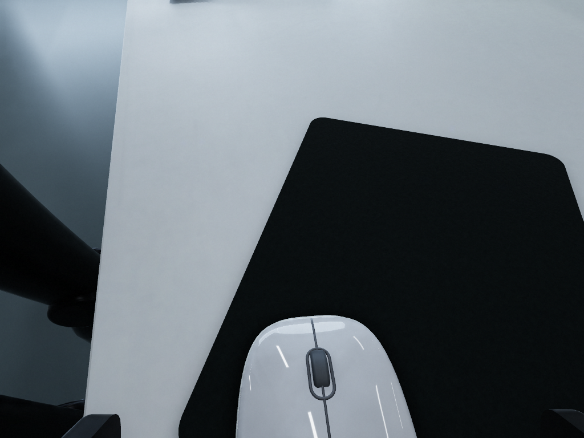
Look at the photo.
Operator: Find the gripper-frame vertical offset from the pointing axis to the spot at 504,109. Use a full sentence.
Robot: The gripper's vertical error to the spot at 504,109, expressed in its own frame, is 0.130m up.
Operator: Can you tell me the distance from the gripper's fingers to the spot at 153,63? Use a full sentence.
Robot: The separation between the fingertips and the spot at 153,63 measures 0.314m.
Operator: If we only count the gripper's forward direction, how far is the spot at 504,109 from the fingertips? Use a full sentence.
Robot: The forward offset of the spot at 504,109 from the gripper's fingertips along the approach axis is 0.169m.
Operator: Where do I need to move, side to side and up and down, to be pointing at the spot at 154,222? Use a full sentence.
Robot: In the wrist camera view, aligning the jaws with the spot at 154,222 takes a move of 0.084m left and 0.044m up.
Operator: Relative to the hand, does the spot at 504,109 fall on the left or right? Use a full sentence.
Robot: Relative to my fingers, the spot at 504,109 is on my right.
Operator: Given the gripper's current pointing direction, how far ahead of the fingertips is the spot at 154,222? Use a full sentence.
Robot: The spot at 154,222 lies ahead of the gripper tips, along the gripper axis, by 0.098m.
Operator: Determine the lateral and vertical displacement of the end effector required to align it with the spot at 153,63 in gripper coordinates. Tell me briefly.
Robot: Shift 0.134m left and 0.186m up.
